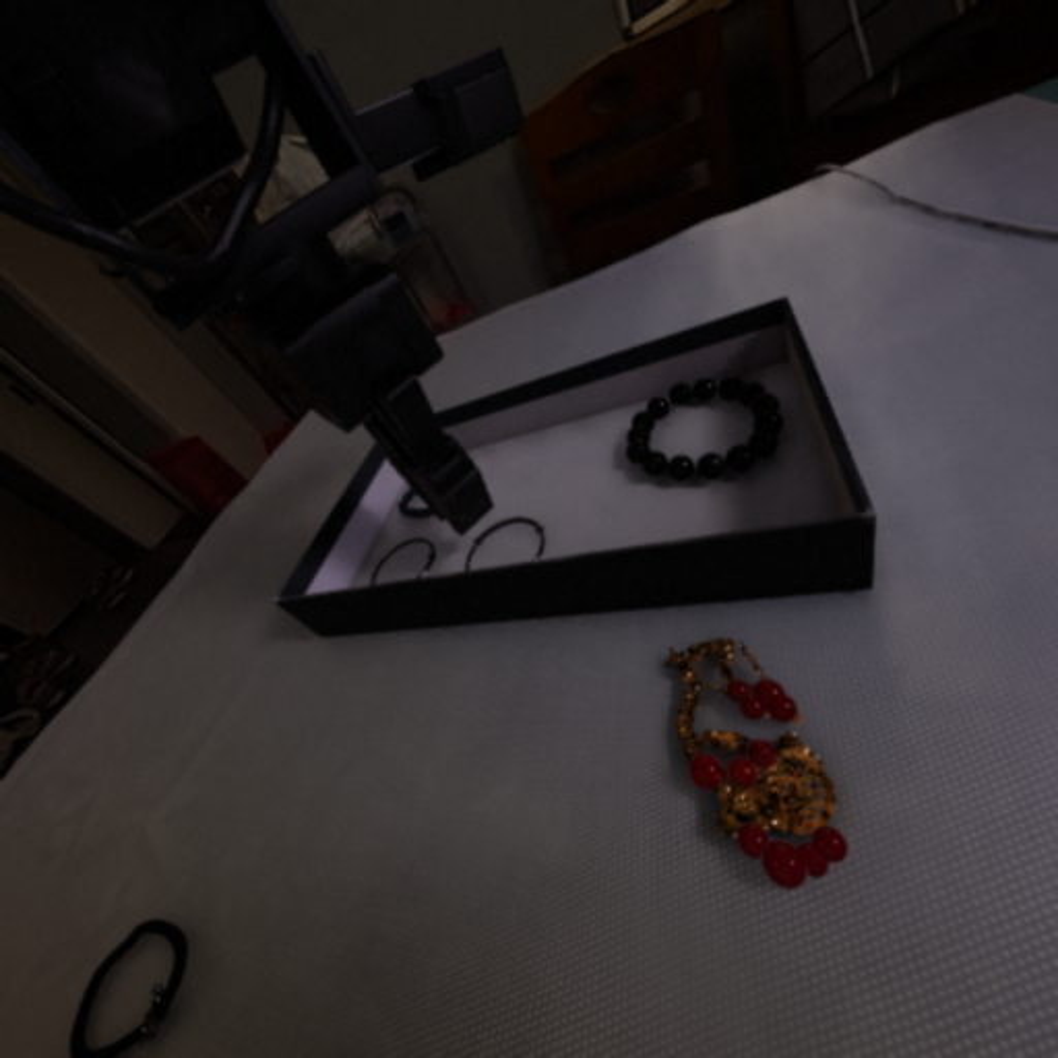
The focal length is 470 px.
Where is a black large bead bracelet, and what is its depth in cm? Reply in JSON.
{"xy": [639, 437], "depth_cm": 29.2}
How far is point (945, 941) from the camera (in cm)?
12.0
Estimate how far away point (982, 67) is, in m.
0.760
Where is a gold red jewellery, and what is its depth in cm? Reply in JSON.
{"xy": [761, 808], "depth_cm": 14.8}
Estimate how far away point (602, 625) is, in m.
0.228
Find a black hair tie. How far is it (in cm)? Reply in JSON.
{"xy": [164, 1001], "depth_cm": 18.5}
